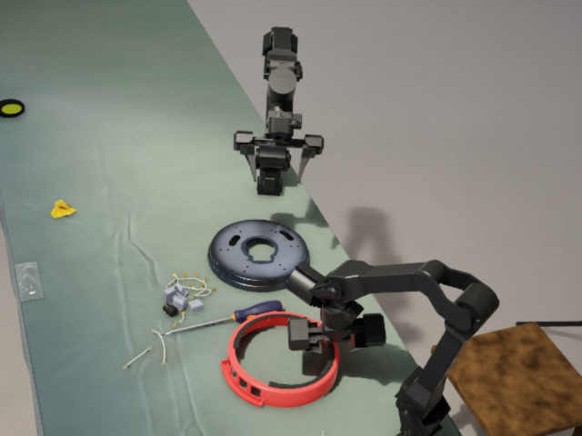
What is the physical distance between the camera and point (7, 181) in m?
2.099

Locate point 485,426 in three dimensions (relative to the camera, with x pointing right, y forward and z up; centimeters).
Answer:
(47.7, 203.5, -51.3)

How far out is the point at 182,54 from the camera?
2739mm

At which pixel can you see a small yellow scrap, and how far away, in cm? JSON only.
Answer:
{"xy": [61, 210], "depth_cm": 201.4}

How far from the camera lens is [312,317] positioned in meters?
1.799

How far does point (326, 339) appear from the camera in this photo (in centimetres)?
156.4

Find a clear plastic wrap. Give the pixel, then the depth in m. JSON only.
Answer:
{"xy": [33, 291], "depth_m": 1.778}

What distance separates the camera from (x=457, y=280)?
1343 millimetres

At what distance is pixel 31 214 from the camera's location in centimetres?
199.9

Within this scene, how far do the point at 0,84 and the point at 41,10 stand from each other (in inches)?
21.56

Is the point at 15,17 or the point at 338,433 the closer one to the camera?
the point at 338,433

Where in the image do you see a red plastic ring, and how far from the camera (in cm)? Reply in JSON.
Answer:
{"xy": [291, 392], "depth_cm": 157.2}

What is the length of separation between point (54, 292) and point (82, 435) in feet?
1.292

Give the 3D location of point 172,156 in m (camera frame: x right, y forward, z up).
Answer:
(-0.323, 2.250, 0.167)

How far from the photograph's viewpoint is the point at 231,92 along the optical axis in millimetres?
2562

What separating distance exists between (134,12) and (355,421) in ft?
6.277

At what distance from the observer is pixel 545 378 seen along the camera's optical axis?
217.0cm

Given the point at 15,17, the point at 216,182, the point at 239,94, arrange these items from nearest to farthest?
1. the point at 216,182
2. the point at 239,94
3. the point at 15,17

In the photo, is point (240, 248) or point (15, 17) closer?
point (240, 248)

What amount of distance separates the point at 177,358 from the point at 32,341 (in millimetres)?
297

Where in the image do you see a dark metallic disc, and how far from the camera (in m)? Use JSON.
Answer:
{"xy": [257, 279], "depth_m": 1.838}
